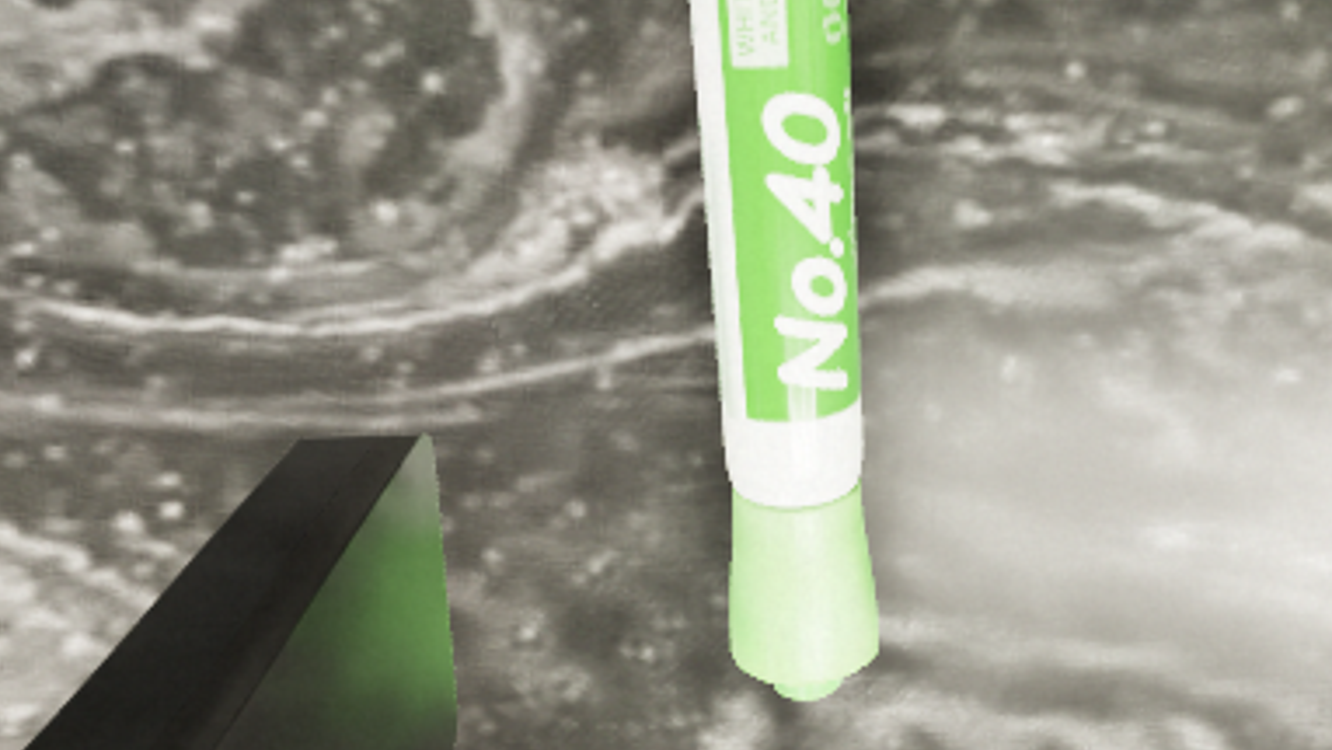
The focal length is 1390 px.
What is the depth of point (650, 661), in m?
0.187
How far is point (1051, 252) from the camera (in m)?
0.169
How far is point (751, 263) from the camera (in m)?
0.152
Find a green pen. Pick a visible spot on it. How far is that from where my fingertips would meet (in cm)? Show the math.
Where the fingertips would meet: pixel (926, 543), depth: about 8.9 cm
Green pen: pixel (775, 284), depth: about 15.2 cm
Ahead = object depth - fingertip depth = 15.2 - 8.9 = 6.3 cm
Right of the fingertips: about -1.2 cm
Down from the fingertips: about -1.7 cm
Distance = sqrt(ahead^2 + right^2 + down^2) = sqrt(6.3^2 + (-1.2)^2 + (-1.7)^2) = 6.6 cm
